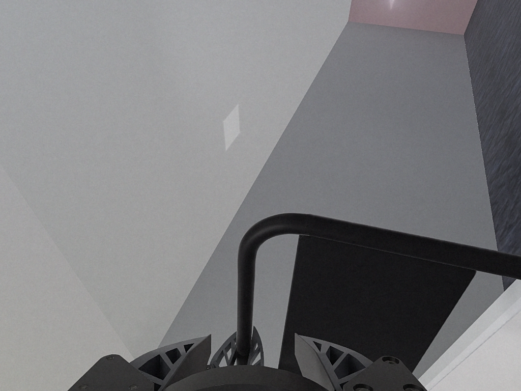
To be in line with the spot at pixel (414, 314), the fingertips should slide 5 inches to the right.
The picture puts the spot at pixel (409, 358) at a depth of 12 inches.
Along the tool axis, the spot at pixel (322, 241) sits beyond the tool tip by 3 inches.
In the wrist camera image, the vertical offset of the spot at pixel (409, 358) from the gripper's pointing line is 3 inches down.
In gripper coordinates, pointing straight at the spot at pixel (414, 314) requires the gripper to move down.
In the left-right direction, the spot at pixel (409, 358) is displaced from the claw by 6 inches to the right.
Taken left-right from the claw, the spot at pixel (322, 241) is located 2 inches to the right.
